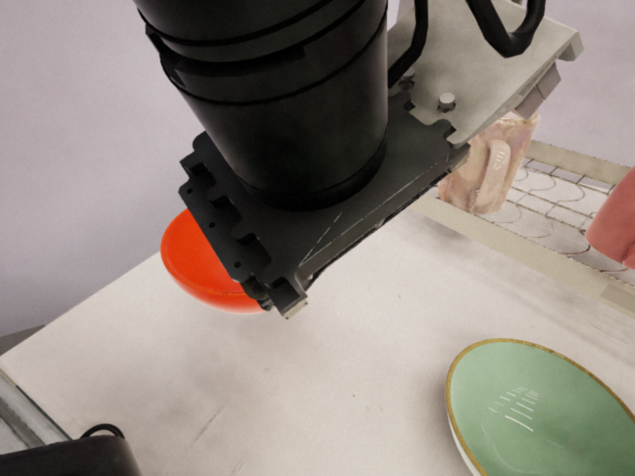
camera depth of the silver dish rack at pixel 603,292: 310 millimetres
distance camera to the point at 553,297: 387 millimetres
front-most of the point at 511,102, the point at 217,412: the point at 511,102
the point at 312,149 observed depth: 86 millimetres
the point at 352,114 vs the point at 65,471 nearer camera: the point at 352,114
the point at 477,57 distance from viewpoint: 120 millimetres
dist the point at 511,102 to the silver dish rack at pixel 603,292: 289 millimetres
